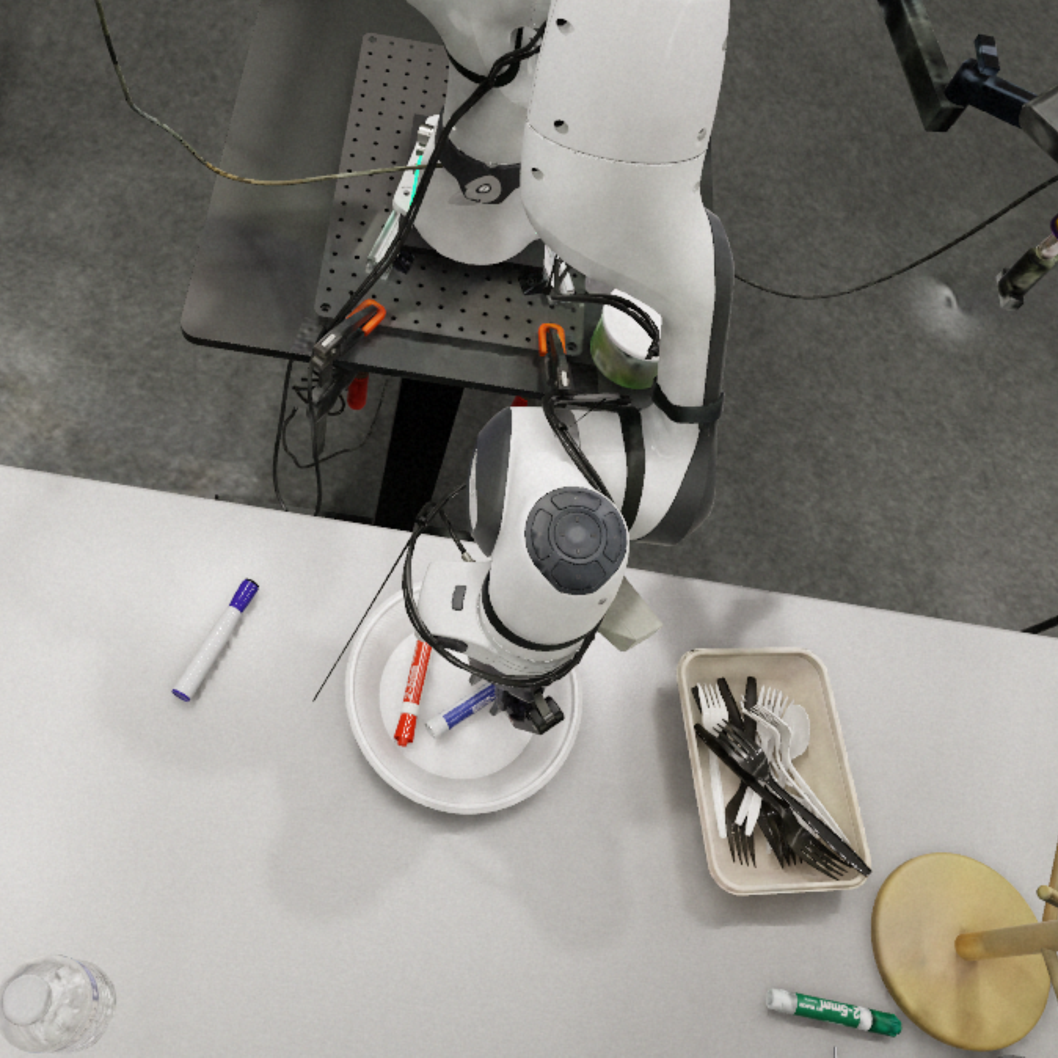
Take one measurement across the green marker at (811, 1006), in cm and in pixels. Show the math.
True size ≈ 8.9 cm
Endpoints: (766, 997), (870, 1020)
Size in the image = √((870 − 766)² + (1020 − 997)²) = 107 px
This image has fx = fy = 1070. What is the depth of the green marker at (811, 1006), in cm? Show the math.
Depth = focal length × true size / size in the image = 1070 × 8.9 / 107 = 89.0 cm
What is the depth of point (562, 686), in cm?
101.7
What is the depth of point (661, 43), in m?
0.57
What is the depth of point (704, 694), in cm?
104.0
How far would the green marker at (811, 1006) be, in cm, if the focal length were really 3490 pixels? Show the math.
Depth = focal length × true size / size in the image = 3490 × 8.9 / 107 = 290.3 cm
